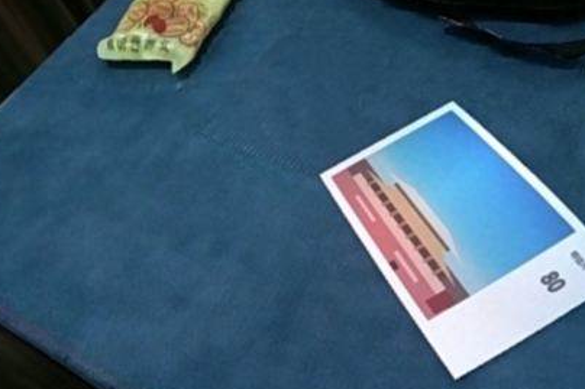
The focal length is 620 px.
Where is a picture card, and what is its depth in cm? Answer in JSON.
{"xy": [485, 281], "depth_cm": 29.2}
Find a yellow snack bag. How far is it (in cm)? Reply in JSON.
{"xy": [178, 7], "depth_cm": 45.6}
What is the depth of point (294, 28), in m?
0.45
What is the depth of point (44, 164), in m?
0.42
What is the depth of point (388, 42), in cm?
41.6
